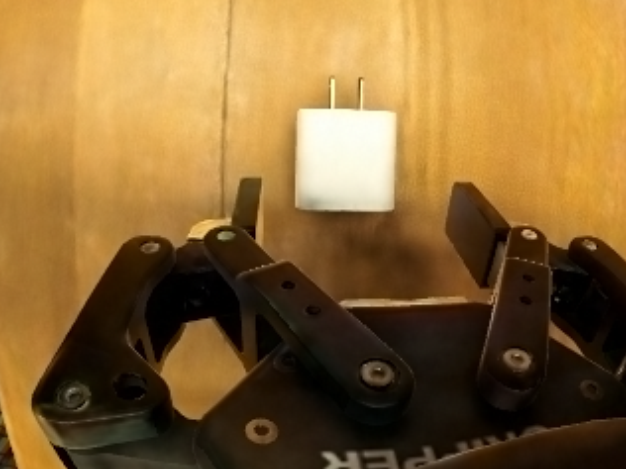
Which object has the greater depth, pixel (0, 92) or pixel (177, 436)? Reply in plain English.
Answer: Of the two, pixel (0, 92) and pixel (177, 436), the farther is pixel (0, 92).
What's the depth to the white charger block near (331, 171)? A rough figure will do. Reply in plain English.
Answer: From the viewpoint of this photo, the white charger block near (331, 171) is 18 centimetres away.
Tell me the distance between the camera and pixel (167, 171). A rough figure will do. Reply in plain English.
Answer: As far as I can tell, pixel (167, 171) is 20 centimetres from the camera.
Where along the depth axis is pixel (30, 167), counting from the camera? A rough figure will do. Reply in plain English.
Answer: Pixel (30, 167) appears at a camera distance of 20 centimetres.
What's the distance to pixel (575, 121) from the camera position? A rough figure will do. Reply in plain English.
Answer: The estimated depth of pixel (575, 121) from the camera is 22 centimetres.
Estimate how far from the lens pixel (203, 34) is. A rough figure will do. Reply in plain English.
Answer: From where the picture was taken, pixel (203, 34) is about 19 centimetres away.
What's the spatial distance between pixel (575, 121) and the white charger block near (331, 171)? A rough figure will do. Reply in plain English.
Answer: Pixel (575, 121) and the white charger block near (331, 171) are 14 centimetres apart.
